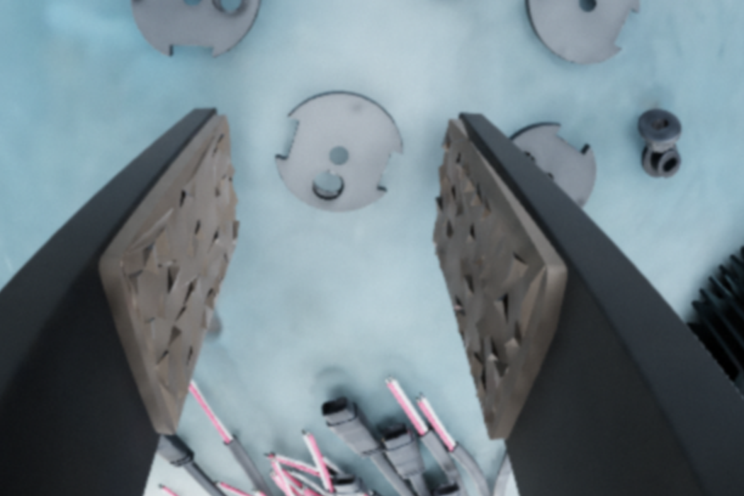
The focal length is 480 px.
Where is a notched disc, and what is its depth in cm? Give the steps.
Position in the image: (364, 124)
Endpoints: (293, 137), (385, 165)
Size in the image = √((385 − 293)² + (165 − 137)²) = 96 px
Physical size ≈ 1.8 cm
Distance from the camera = focal length × physical size / size in the image = 480 × 1.8 / 96 = 9.0 cm
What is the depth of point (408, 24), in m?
0.080
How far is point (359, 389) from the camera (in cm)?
12.8
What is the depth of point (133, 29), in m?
0.078
